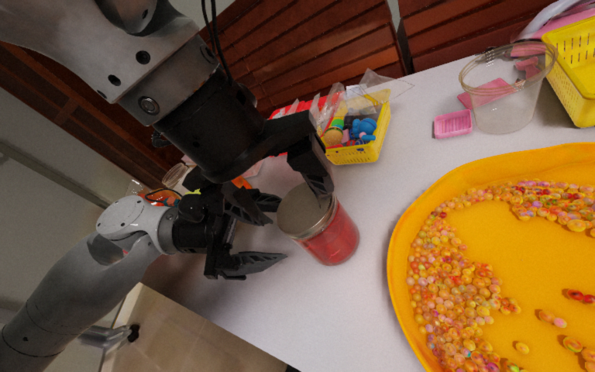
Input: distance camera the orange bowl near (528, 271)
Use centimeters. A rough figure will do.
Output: 23 centimetres
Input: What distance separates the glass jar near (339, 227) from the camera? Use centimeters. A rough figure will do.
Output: 30 centimetres
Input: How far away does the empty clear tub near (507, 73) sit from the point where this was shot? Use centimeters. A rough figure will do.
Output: 33 centimetres
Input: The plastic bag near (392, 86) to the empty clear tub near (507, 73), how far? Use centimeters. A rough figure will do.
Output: 16 centimetres
